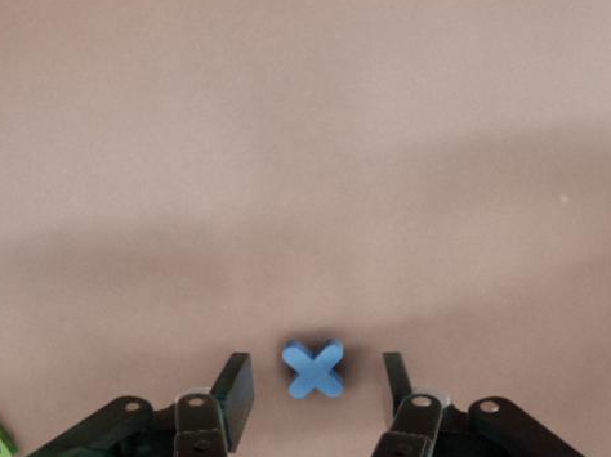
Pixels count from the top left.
Is the green letter at pixel x=5, y=448 more remote from the camera than the spot at x=378, y=4? yes
Find out if the spot at x=102, y=298 is farther than 10 cm from the camera yes
Tell me the distance from the camera to the spot at x=356, y=393. Use cm. Roughly is fine. Number only. 18
What distance separates the spot at x=137, y=98 from the camera, in cm? Roughly is fine. Number only. 17
